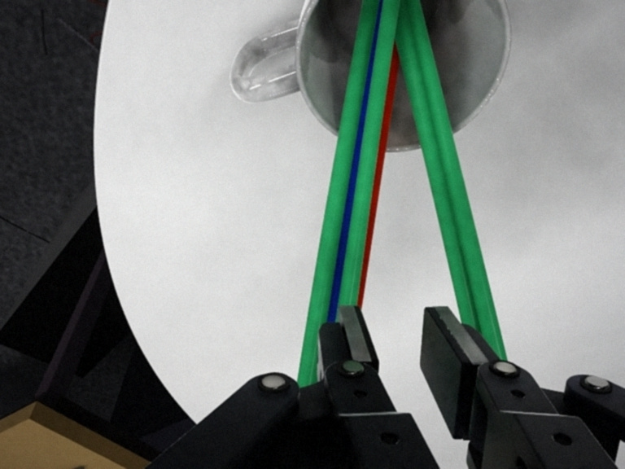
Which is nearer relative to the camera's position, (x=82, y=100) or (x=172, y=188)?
(x=172, y=188)

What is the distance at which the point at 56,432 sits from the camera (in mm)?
613

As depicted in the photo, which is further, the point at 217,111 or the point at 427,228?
the point at 427,228

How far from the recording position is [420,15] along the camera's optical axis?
9.93 inches

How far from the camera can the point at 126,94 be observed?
13.43 inches

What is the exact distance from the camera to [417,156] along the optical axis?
371 mm

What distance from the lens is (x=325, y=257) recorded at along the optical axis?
0.750 feet

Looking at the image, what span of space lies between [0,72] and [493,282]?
1099 millimetres

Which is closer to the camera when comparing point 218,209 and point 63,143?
point 218,209

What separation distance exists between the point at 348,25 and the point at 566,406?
24.5 centimetres

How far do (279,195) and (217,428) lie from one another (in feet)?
0.990

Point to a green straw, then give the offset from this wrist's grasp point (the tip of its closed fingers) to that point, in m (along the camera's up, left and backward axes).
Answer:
(387, 12), offset (0.136, -0.011, -0.076)

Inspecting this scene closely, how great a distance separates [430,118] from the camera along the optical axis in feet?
0.808

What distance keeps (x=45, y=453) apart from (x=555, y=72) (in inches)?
26.83

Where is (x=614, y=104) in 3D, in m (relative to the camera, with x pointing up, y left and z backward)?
(0.085, -0.198, -0.345)

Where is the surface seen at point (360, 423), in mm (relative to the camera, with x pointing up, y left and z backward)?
(-33, -8, -93)

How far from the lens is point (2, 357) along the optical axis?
1.722 metres

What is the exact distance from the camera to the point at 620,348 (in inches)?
20.14
